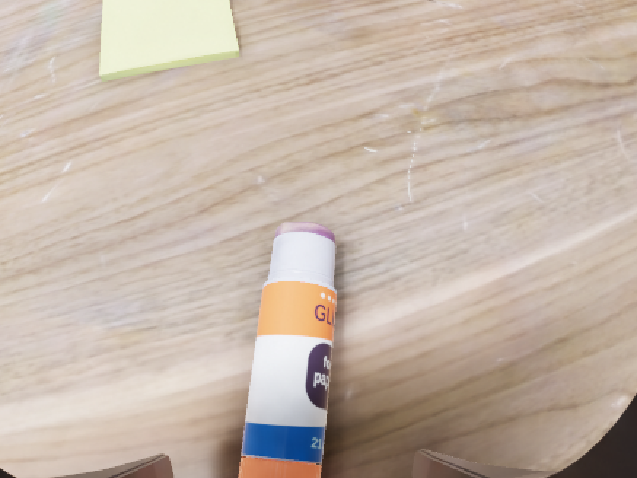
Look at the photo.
[request] How far should I advance the hand so its fingertips are level with the spot at pixel (491, 232) in centimeters? Return JSON.
[reply] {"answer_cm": 9.5}
[request] Does the TCP fall short of the spot at pixel (321, 34) after 40 centimeters along its heading? Return JSON.
[reply] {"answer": false}
[request] Need to know: does aligning with the spot at pixel (491, 232) require a leftward move of the jaws? Return JSON.
[reply] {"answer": false}
[request] What planar nudge makes the fingers point straight at the spot at pixel (321, 34) in centimeters? Return JSON. Use signs: + is right and down.
[reply] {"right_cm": 1.8, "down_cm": -10.7}
